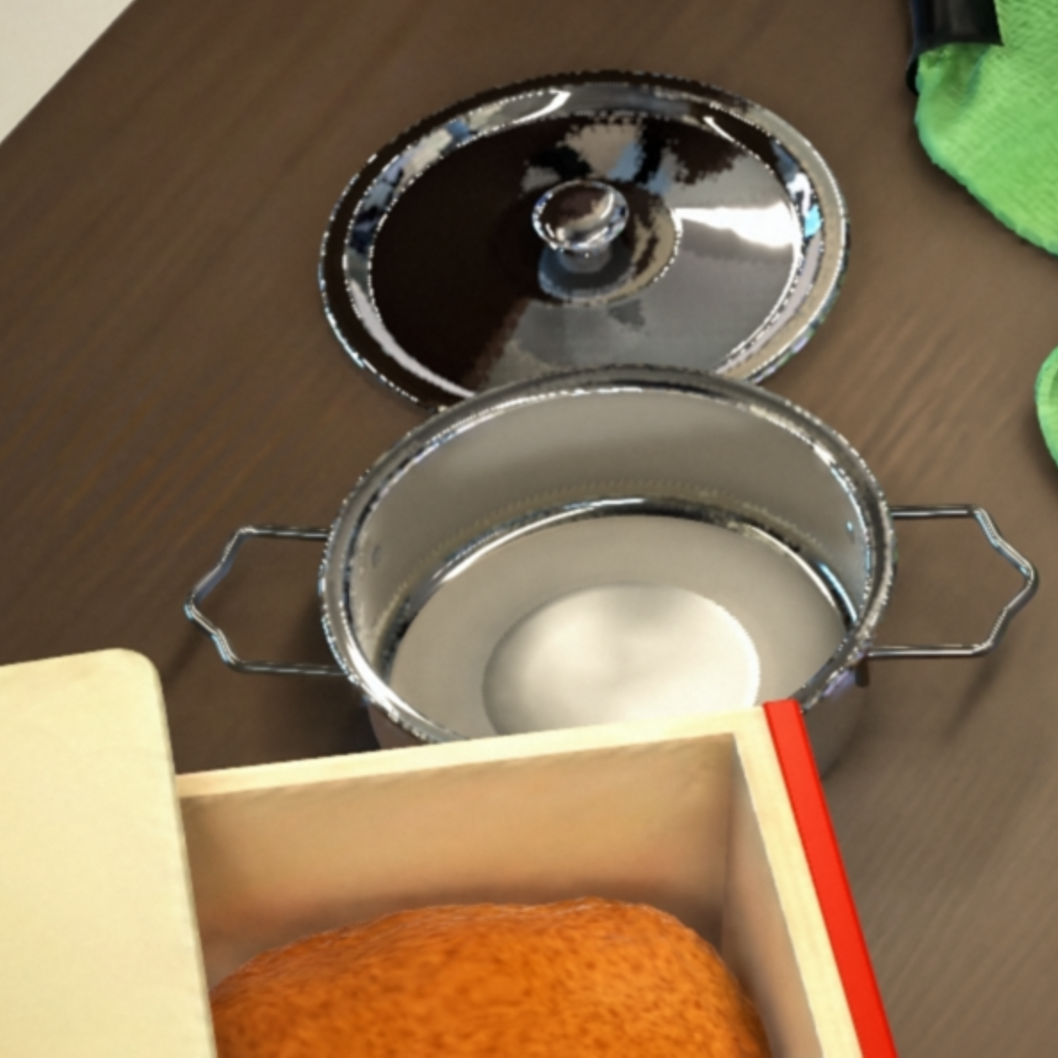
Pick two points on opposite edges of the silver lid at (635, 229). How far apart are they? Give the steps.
True size ≈ 9.8 cm
Opposite edges: (319, 258), (847, 211)
Apparent size = √((847 − 319)² + (258 − 211)²) = 530 px
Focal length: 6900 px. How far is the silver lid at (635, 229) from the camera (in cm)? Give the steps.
Depth = focal length × true size ÷ apparent size = 6900 × 9.8 ÷ 530 = 127.6 cm
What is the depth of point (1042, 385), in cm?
122.6
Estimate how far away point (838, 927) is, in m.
1.040
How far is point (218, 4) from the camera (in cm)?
133.9
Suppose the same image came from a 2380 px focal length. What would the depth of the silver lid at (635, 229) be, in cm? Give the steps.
Depth = focal length × true size ÷ apparent size = 2380 × 9.8 ÷ 530 = 44.0 cm
